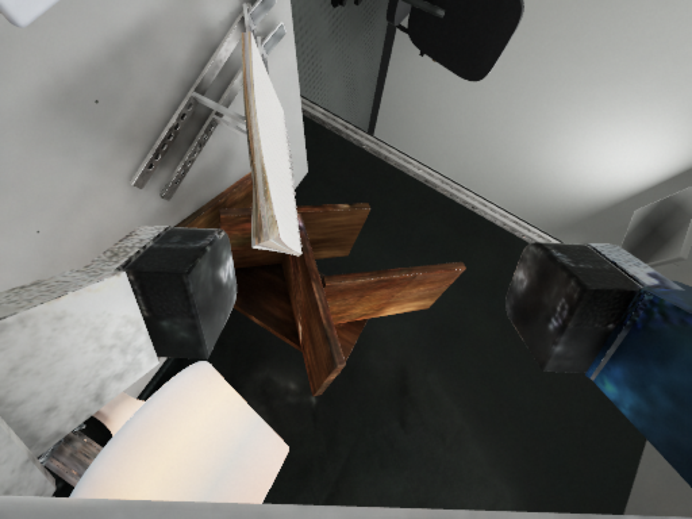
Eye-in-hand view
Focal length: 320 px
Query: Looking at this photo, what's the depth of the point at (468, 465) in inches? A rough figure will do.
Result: 30 inches
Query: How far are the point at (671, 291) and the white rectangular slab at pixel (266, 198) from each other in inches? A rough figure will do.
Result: 10 inches
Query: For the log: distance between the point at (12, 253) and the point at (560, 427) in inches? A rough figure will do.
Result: 41 inches
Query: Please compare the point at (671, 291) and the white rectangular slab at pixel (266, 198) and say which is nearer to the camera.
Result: The point at (671, 291)
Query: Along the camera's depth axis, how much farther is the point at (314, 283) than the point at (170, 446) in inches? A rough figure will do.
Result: 5 inches
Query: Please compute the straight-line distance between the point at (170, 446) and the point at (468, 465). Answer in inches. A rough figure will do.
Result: 28 inches
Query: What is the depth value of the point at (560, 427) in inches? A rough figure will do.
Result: 31 inches
